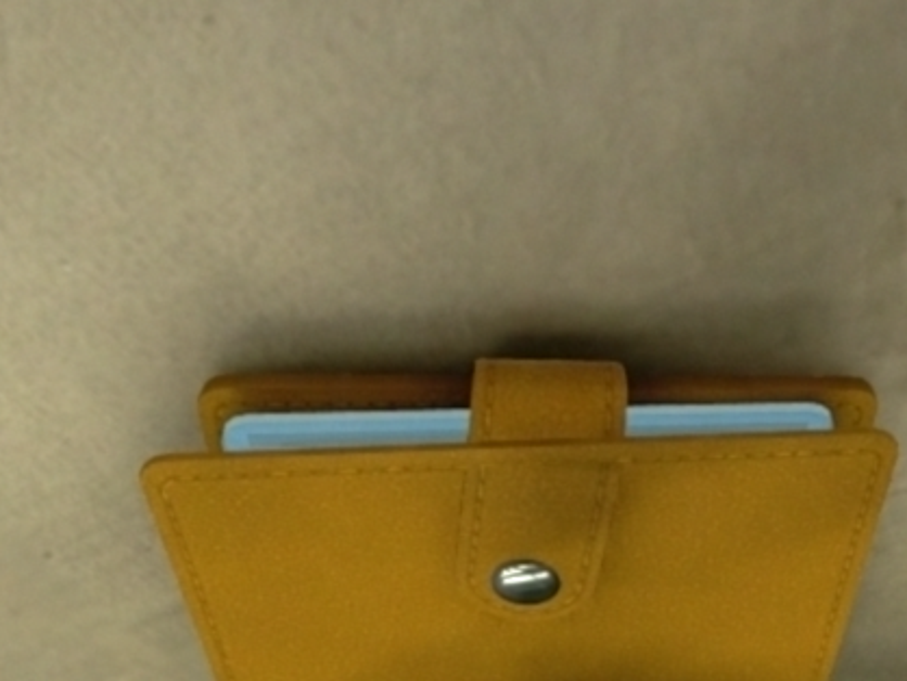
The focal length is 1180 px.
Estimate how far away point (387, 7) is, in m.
0.137
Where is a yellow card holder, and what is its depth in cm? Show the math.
Location: (634, 523)
Endpoints: (169, 559), (873, 534)
Apparent span = sqrt((873 - 169)**2 + (559 - 534)**2) = 704 px
True span ~ 10.4 cm
Depth = focal length * true span / apparent span = 1180 * 10.4 / 704 = 17.4 cm
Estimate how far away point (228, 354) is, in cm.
17.5
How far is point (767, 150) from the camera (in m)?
0.154
